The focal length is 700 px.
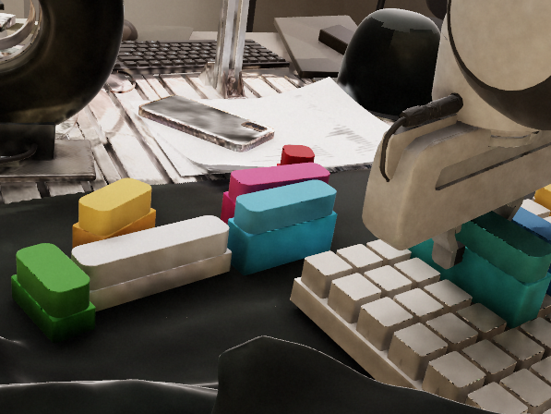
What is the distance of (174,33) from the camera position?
123.7 cm

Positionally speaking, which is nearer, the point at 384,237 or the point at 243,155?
the point at 384,237

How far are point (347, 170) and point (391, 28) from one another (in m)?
0.26

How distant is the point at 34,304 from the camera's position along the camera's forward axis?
18.60 inches

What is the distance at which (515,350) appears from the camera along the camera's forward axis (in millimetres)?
460

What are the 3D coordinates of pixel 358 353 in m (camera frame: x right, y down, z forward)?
(0.057, 0.100, 0.479)

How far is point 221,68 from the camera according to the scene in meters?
0.94

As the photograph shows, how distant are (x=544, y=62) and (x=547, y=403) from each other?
0.23 metres

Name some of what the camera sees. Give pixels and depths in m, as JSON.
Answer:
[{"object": "smartphone", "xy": [210, 117], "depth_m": 0.832}, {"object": "green block", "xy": [64, 296], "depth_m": 0.454}]

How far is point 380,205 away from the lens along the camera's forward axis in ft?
1.45

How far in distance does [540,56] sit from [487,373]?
0.744 feet

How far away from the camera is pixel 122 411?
345 mm

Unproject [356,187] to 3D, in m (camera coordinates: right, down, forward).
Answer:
(0.087, -0.021, 0.751)

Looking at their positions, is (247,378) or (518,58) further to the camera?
(247,378)

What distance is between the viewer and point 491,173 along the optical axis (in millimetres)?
467

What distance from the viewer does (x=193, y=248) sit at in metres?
0.53

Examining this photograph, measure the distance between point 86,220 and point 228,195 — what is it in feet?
0.44

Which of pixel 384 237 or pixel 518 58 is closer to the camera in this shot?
pixel 518 58
